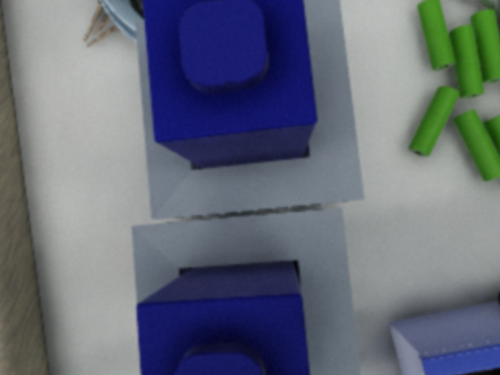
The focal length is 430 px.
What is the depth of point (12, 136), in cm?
27.4
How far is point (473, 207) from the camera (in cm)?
24.6
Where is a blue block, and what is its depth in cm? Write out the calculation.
Position in the image: (215, 77)
Opposite edges: (148, 77), (311, 58)
Apparent size = √((311 - 148)² + (77 - 58)²) = 164 px
Physical size ≈ 4.7 cm
Distance = focal length × physical size / apparent size = 430 × 4.7 / 164 = 12.3 cm
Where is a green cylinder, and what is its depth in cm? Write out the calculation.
Position in the image: (476, 131)
Opposite edges: (463, 114), (496, 177)
Apparent size = √((496 - 463)² + (177 - 114)²) = 71 px
Physical size ≈ 3.9 cm
Distance = focal length × physical size / apparent size = 430 × 3.9 / 71 = 23.6 cm
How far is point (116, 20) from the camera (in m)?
0.262
